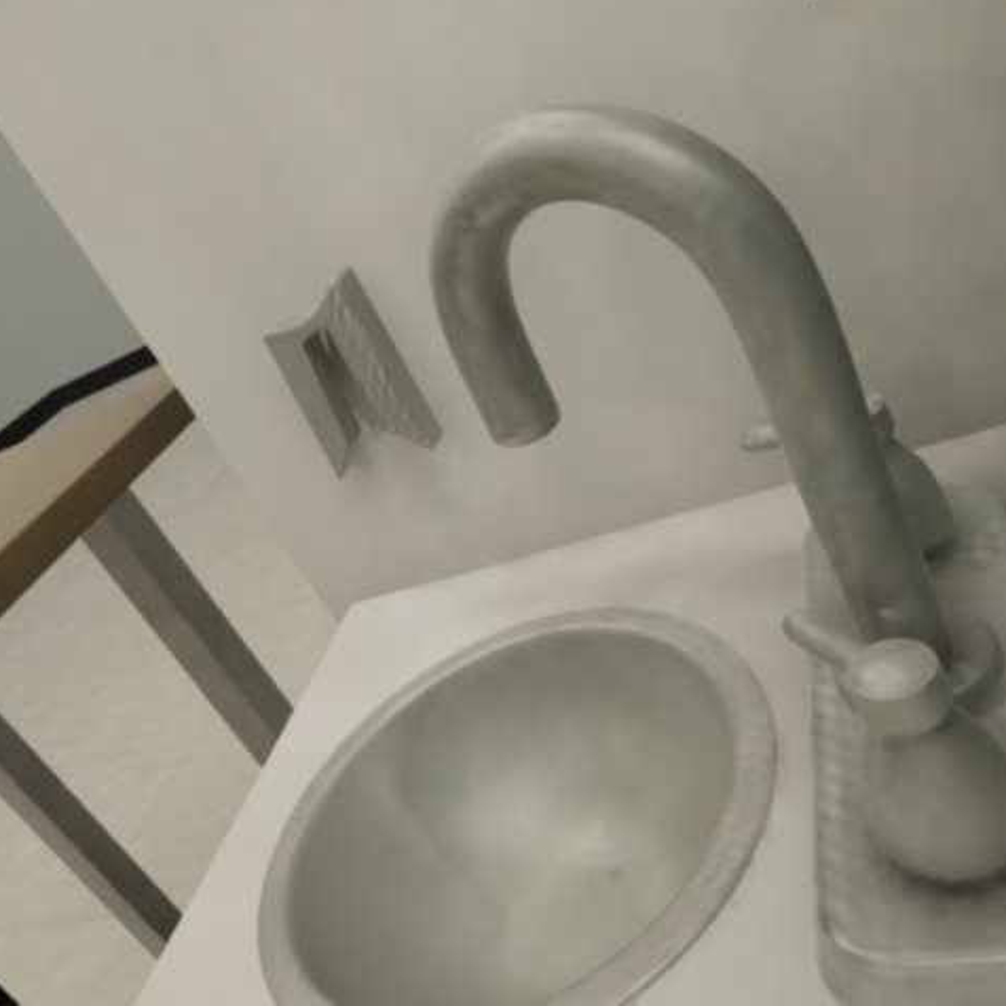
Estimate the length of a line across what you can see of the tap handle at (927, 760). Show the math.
Actual span ≈ 4.8 cm
Opposite edges: (875, 642), (982, 885)
Span in pixels = √((982 - 875)² + (885 - 642)²) = 266 px
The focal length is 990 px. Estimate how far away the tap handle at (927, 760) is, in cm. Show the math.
Distance = focal length × actual span / span in pixels = 990 × 4.8 / 266 = 17.9 cm
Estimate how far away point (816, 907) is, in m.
0.196
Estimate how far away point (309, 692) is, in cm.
39.0
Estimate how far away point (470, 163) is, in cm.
20.7
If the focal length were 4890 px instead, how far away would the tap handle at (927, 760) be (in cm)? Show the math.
Distance = focal length × actual span / span in pixels = 4890 × 4.8 / 266 = 88.2 cm
